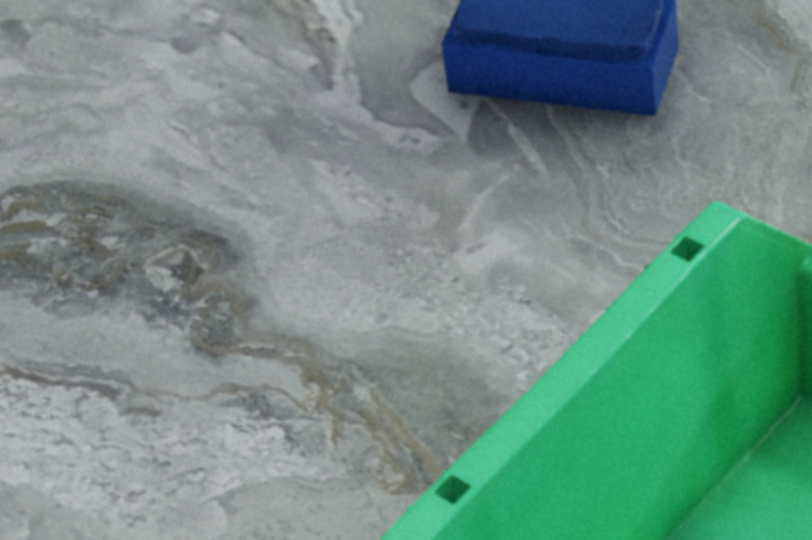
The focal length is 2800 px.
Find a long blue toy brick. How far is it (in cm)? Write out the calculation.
Location: (581, 59)
Edges: (448, 29), (676, 55)
Size in pixels = √((676 − 448)² + (55 − 29)²) = 229 px
True size ≈ 6.8 cm
Distance from the camera = focal length × true size / size in pixels = 2800 × 6.8 / 229 = 83.1 cm
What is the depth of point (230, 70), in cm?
85.1
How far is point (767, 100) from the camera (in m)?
0.825
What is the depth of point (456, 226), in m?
0.793
